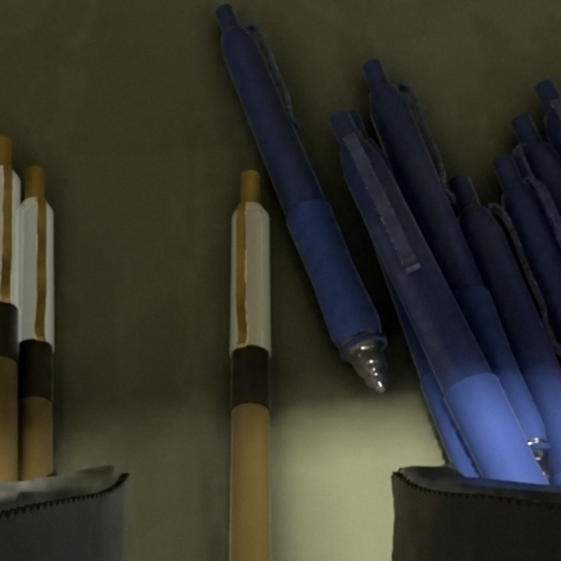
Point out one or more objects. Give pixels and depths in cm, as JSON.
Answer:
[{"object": "gold tipped pen", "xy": [252, 553], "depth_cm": 19.5}]

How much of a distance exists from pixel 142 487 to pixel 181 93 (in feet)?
0.415

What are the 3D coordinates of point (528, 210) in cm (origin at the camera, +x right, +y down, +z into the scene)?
(6.5, -1.9, 25.2)

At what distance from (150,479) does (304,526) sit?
1.41 inches

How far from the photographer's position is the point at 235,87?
0.281 meters

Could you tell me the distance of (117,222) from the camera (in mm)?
253

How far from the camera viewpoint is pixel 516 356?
0.228m

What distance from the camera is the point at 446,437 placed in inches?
8.53

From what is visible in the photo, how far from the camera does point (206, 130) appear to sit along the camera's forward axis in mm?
275

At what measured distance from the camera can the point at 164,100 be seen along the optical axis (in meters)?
0.281

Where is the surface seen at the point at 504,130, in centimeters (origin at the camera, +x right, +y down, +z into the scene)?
(6.6, -4.5, 28.3)

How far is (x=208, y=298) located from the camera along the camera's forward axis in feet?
0.792

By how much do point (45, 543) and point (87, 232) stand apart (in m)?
0.214

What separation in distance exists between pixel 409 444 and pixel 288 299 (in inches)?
1.88

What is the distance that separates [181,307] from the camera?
0.239 meters
